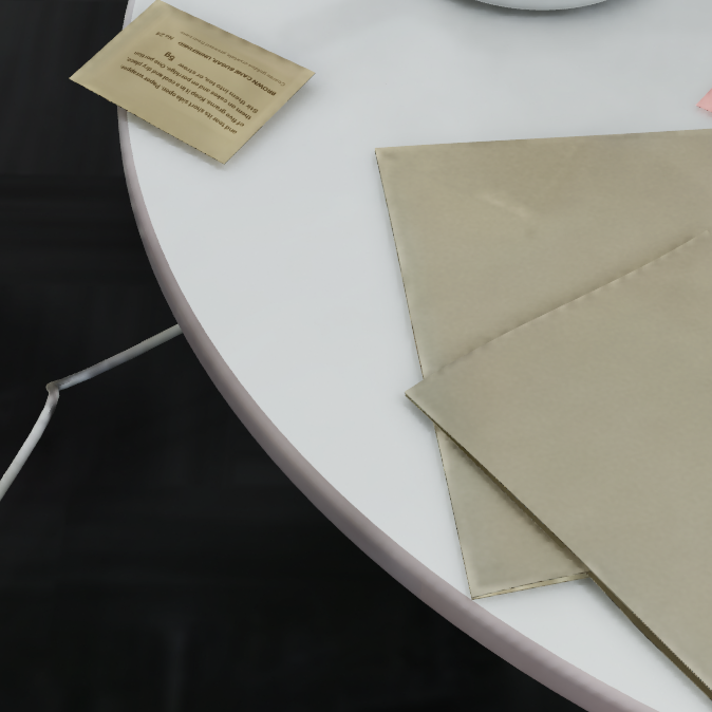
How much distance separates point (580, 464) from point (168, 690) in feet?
2.748

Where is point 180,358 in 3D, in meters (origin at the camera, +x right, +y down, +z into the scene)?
(-0.138, 0.002, 1.488)

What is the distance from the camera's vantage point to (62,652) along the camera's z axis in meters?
1.299

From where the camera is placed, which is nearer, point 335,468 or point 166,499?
point 335,468

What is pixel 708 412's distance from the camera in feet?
1.638

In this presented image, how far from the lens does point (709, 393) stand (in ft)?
1.653

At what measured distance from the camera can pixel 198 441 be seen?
143.0cm

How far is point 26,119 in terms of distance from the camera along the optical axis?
1.686m

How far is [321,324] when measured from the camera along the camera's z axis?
524mm

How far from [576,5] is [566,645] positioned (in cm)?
25.2

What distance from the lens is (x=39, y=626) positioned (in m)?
1.312

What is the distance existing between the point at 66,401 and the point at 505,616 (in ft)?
3.379

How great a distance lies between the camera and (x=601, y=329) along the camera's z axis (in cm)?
51.9

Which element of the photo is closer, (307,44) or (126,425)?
(307,44)

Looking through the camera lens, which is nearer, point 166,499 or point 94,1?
point 166,499

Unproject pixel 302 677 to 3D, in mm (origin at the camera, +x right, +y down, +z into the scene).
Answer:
(-36, 216, 1289)

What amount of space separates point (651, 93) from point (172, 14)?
6.18 inches
